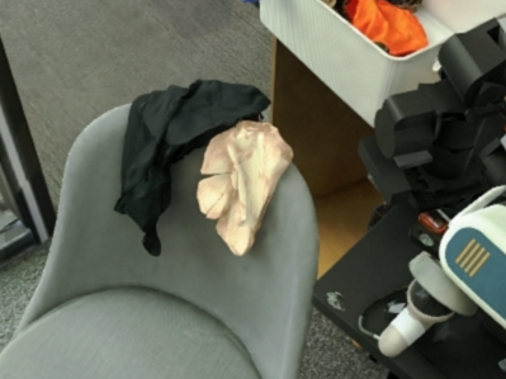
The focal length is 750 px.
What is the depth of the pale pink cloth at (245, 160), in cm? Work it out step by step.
Actual size ≈ 17.3 cm
Opposite edges: (215, 226), (263, 123)
Size in the image = sqrt((263 - 215)^2 + (226 - 123)^2) = 114 px
Distance = focal length * actual size / size in the image = 750 * 17.3 / 114 = 113.8 cm
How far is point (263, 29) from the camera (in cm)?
241.6
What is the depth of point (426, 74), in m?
1.216
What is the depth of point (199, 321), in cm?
130.5
